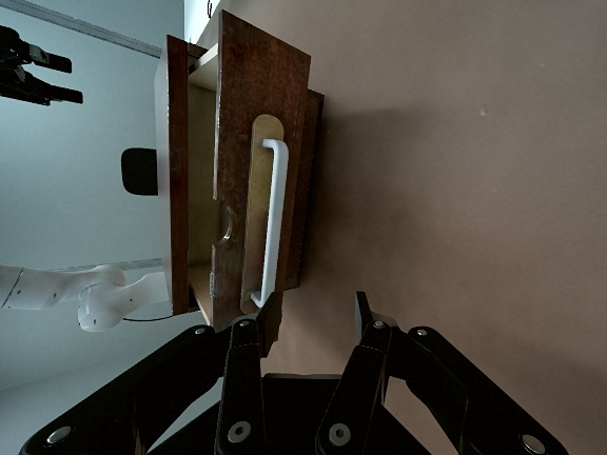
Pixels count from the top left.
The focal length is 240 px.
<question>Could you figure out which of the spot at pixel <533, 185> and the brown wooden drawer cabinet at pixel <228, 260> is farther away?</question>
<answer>The brown wooden drawer cabinet at pixel <228, 260></answer>
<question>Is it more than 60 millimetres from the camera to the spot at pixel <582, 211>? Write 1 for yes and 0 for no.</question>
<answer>1</answer>
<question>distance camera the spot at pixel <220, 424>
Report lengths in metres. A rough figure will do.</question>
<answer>Around 0.06 metres</answer>
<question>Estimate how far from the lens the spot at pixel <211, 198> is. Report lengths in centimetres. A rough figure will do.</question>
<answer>Around 45 centimetres</answer>
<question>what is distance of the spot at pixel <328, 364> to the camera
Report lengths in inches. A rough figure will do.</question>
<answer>Around 16 inches</answer>
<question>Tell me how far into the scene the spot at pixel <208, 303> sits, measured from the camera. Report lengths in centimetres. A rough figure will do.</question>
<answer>Around 36 centimetres</answer>
